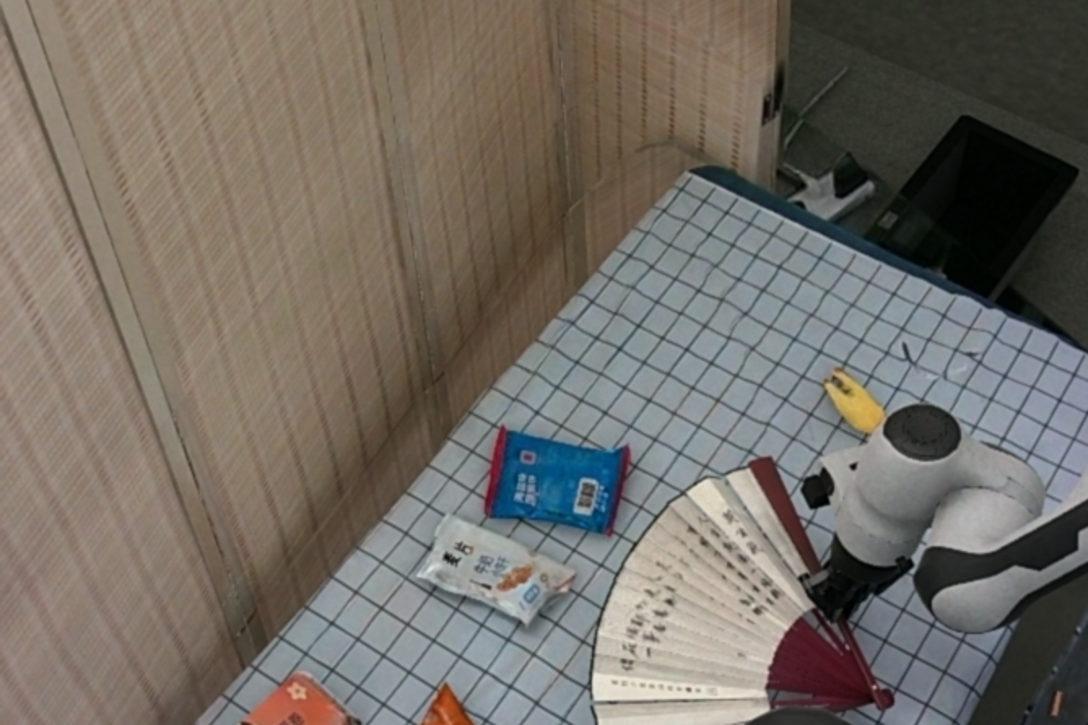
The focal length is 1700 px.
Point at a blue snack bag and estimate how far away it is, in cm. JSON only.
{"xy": [534, 483], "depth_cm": 207.6}
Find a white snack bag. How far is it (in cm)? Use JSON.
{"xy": [487, 561], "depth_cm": 200.9}
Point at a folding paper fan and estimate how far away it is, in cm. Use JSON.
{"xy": [665, 586], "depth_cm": 184.7}
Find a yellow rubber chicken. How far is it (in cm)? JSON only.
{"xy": [844, 399], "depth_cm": 215.2}
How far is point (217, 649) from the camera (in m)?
2.100
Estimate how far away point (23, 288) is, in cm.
146.6
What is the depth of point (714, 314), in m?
2.272
